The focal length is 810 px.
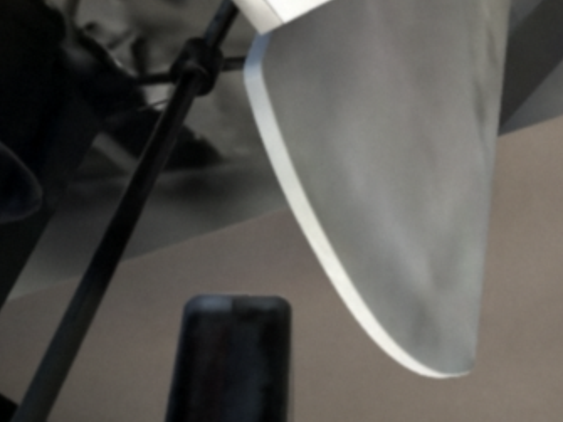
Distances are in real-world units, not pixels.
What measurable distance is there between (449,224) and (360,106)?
11.8 cm

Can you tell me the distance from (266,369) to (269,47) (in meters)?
0.26

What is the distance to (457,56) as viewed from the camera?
1.804ft

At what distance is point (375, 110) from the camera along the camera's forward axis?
1.359 ft

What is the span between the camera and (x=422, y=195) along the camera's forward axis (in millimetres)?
450

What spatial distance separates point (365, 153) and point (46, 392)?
42.5 centimetres

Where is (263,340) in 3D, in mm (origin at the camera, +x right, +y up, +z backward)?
(-2, -14, -86)

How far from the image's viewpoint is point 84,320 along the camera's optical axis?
74.4 centimetres

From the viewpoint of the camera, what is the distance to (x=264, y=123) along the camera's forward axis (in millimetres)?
330

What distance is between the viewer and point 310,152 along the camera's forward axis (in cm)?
34.8

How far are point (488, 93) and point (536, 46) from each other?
2.348 ft

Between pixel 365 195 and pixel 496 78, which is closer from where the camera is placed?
pixel 365 195

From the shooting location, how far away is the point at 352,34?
0.41 meters

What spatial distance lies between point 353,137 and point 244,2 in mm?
97

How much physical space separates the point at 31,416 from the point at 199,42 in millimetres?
480

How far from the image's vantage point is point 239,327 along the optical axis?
8.8 cm

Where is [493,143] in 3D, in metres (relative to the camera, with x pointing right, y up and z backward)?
(0.155, 0.049, -0.585)

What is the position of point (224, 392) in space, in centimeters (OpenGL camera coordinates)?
(-0.6, -1.8, -8.2)

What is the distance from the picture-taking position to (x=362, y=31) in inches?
16.43
